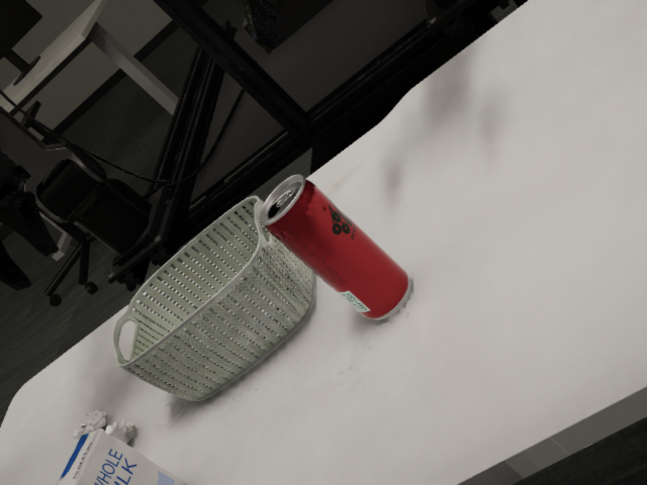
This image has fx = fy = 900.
the red soda can at pixel [322, 220] depth ... 762 millimetres
point [120, 483] vs point [274, 158] nearer camera ... point [120, 483]
which nearer point [465, 220] or point [438, 108] ... point [465, 220]
the green basket at pixel [191, 356] camera depth ... 903 millimetres
distance from camera to point [616, 142] ... 746 millimetres
point [199, 15] depth value ... 1197 millimetres
depth reading for point [490, 280] ... 745 millimetres
